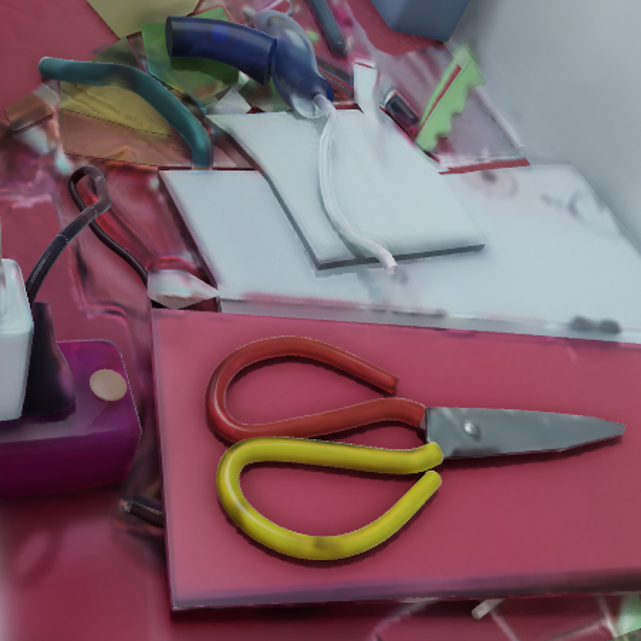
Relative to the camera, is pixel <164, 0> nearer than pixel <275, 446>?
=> No
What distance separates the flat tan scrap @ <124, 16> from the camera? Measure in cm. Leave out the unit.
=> 59.2
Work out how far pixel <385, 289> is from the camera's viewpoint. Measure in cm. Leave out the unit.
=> 46.9
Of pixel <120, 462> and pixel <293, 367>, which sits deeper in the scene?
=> pixel <293, 367>
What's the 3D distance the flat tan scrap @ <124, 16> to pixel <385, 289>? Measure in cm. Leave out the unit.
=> 29.3
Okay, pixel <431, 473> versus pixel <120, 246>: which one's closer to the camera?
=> pixel <431, 473>
